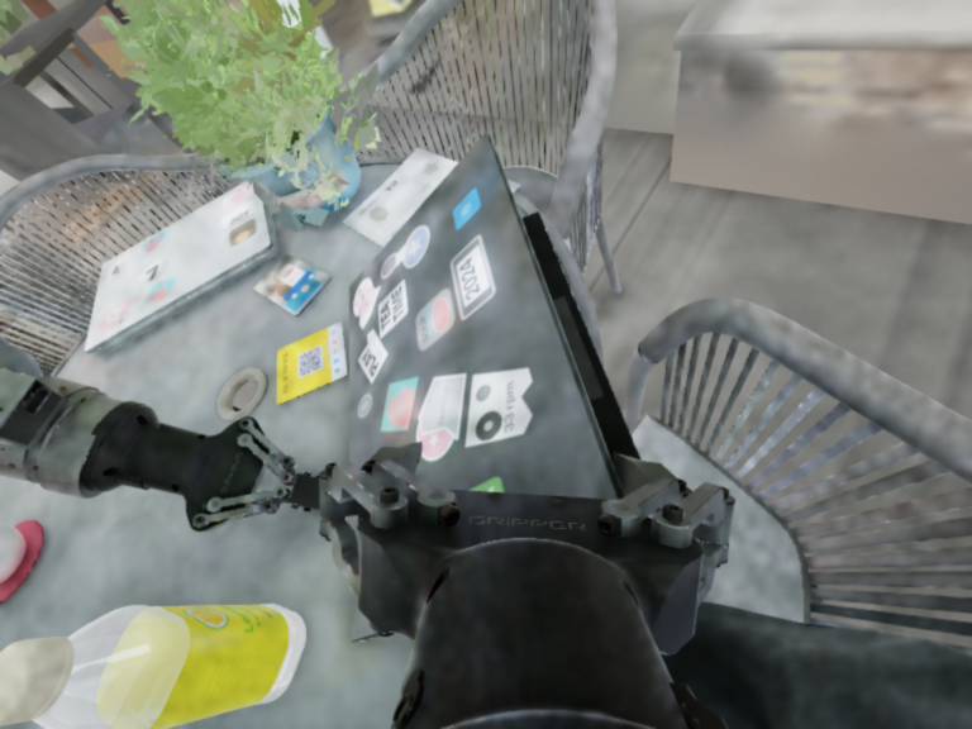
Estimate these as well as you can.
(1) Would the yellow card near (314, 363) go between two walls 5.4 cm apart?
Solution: No
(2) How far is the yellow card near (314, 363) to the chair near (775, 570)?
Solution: Roughly 61.8 cm in a straight line.
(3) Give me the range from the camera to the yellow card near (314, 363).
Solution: Its depth is about 47.9 cm.
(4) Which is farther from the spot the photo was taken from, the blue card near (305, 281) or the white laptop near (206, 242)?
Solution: That would be the white laptop.
